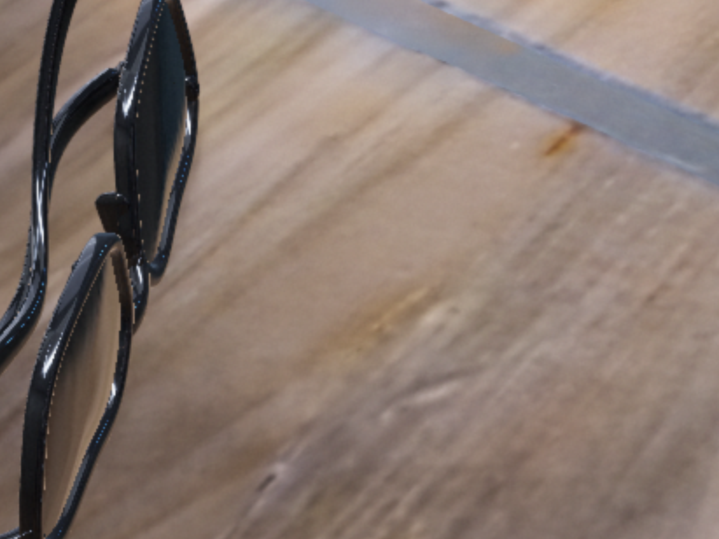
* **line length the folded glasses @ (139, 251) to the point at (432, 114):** 3.5 in
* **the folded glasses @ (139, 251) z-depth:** 22.1 in
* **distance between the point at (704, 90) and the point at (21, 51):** 5.5 in
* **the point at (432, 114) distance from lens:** 24.6 in
